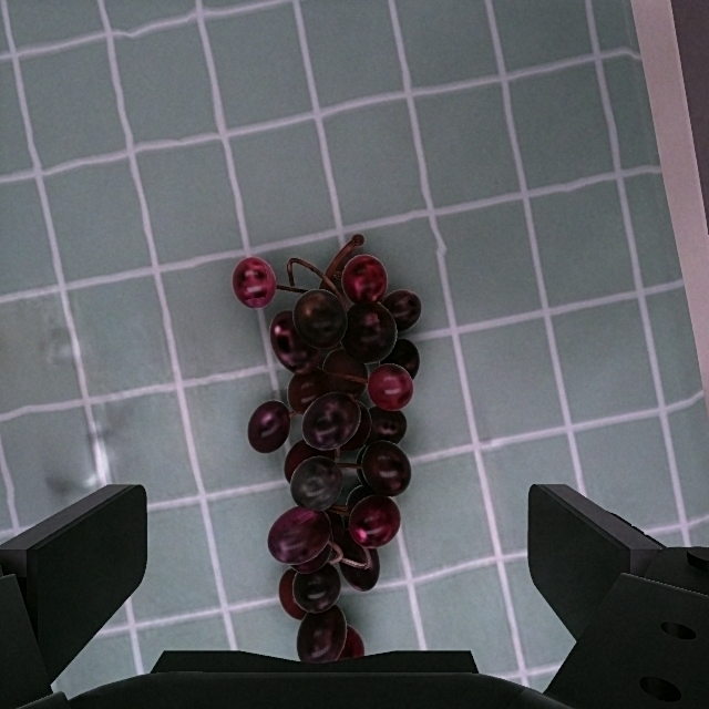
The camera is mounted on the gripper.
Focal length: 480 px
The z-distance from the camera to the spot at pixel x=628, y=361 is 19.7 centimetres.
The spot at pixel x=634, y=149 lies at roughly 19.6 centimetres from the camera.
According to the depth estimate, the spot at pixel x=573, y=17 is 19.5 centimetres from the camera.
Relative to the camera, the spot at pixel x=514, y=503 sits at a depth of 19.8 centimetres.
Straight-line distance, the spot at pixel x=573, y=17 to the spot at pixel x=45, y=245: 23.2 centimetres.
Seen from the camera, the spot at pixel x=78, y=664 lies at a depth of 19.9 centimetres.
